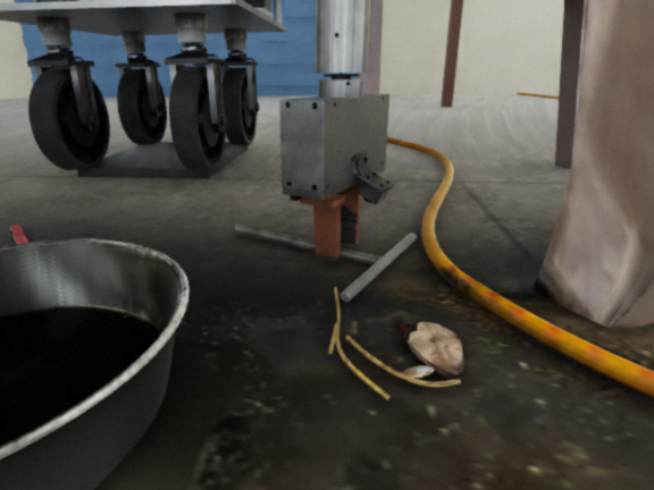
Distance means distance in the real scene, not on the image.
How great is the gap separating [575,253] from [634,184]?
2.62 inches

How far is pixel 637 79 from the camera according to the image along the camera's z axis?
309mm

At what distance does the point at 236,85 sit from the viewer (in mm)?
999

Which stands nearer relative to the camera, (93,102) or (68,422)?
(68,422)

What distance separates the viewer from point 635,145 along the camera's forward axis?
1.051ft

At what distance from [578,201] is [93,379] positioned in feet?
1.20

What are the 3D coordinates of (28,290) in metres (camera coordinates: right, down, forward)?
(-0.224, 0.034, 0.318)

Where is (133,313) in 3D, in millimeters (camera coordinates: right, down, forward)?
(-143, 51, 317)

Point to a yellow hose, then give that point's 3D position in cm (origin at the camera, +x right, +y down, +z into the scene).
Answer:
[566, 343], at (16.6, 6.9, 31.7)

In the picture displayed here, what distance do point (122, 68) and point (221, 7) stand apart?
1.683 ft

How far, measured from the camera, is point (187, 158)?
0.76 meters

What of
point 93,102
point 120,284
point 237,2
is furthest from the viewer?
point 93,102

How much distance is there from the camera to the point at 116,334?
11.50 inches

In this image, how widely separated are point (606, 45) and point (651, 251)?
0.15 meters

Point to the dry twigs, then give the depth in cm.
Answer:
[418, 371], 29.0 cm

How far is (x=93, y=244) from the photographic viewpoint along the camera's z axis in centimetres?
32.3

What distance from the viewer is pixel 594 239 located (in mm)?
353

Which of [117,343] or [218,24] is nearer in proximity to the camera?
[117,343]

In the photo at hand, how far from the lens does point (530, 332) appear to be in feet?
1.11
